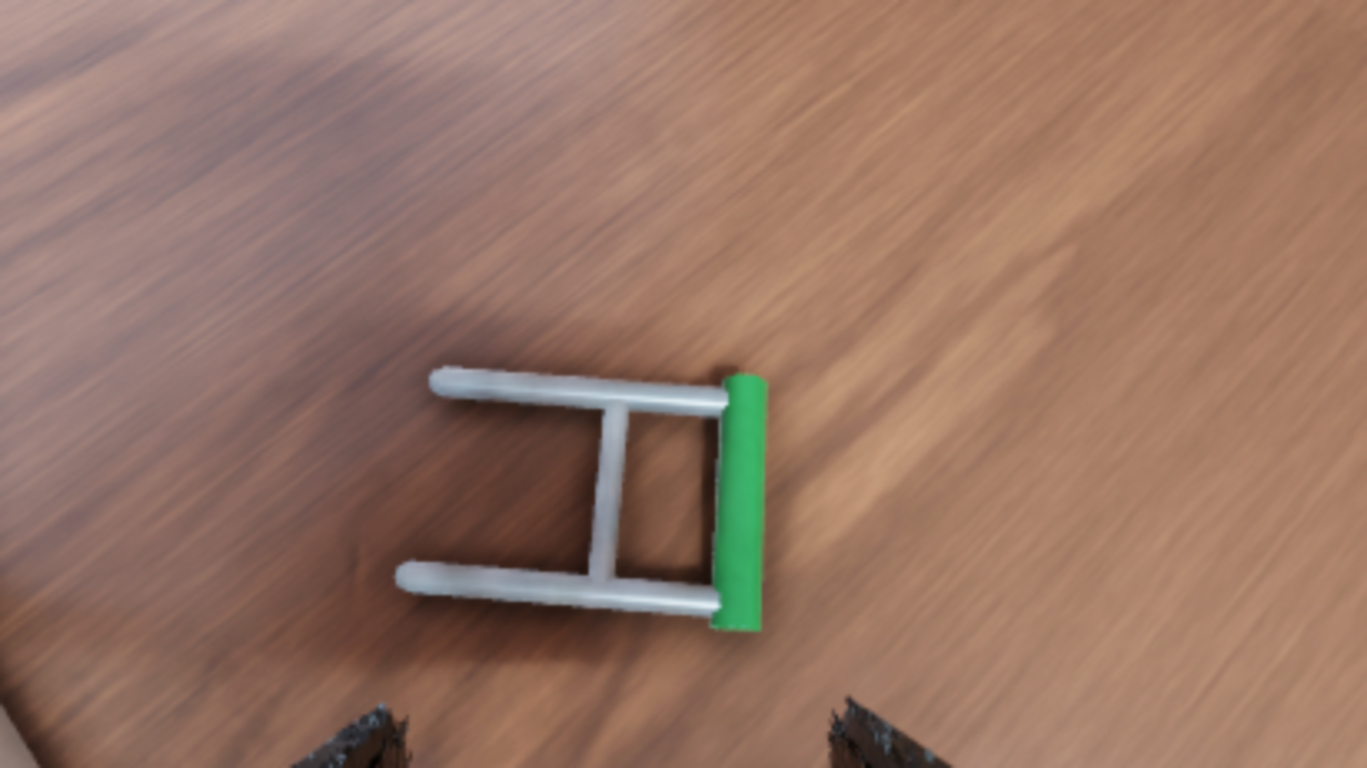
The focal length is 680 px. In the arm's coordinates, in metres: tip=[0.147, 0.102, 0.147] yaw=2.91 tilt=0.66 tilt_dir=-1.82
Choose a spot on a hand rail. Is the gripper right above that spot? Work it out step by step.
Hand rail: pixel (736, 533)
Going straight down, the gripper lands at: (615, 711)
Offset right in the image ≈ 0.028 m
Offset up in the image ≈ 0.039 m
Image right, in the arm's axes = (cos(yaw), sin(yaw)) = (cos(2.91), sin(2.91)) = (-0.973, 0.230)
Image up, in the arm's axes = (-sin(yaw), cos(yaw)) = (-0.230, -0.973)
Move = offset right × image right + offset up × image up = 0.028 × (-0.973, 0.230) + 0.039 × (-0.230, -0.973) = (-0.036, -0.032) m
Target = tip + move = (0.147, 0.102) + (-0.036, -0.032) = (0.111, 0.070) m
Distance to move = √((-0.036)² + (-0.032)²) = 0.048 m
Lined up (within 0.02 m)? 0.048 ≥ 0.02, so no
